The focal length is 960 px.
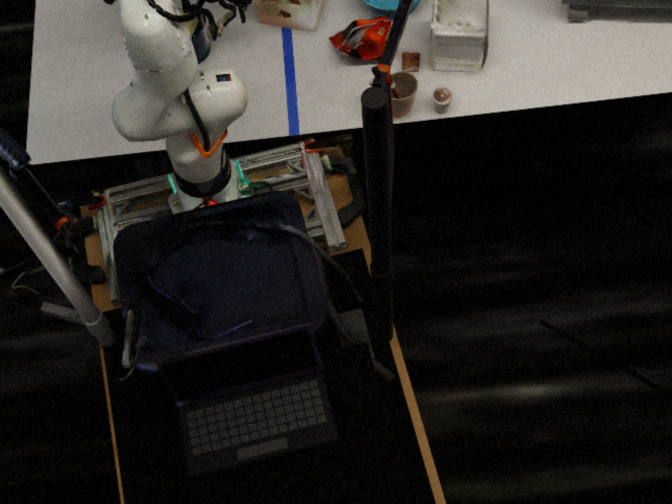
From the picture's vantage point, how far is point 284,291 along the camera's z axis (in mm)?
1827

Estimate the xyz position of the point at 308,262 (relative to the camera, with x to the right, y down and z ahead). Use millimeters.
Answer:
(-52, 19, 1837)

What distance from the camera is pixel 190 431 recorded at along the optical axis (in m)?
1.724

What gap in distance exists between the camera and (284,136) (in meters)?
2.182

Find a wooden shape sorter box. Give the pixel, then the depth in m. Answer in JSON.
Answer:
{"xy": [309, 7], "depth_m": 2.223}

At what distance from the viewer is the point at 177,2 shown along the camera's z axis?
2.370 metres

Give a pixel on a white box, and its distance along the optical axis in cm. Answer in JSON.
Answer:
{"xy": [462, 49], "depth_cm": 215.0}

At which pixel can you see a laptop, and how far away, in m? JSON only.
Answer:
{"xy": [265, 398], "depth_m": 1.743}

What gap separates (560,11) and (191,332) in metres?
1.185

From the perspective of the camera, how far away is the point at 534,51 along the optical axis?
2.240m

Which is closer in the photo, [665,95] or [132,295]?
[132,295]

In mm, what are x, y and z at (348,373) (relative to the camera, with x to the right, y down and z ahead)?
(22, 223, 1770)

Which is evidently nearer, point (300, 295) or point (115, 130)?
point (300, 295)

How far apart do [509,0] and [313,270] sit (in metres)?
0.923

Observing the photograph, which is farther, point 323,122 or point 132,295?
point 323,122

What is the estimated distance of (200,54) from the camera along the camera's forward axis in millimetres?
2264

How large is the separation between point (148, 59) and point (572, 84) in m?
1.049

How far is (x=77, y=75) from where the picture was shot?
7.521 ft

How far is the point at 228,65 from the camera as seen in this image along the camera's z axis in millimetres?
2277

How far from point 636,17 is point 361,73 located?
2.180ft
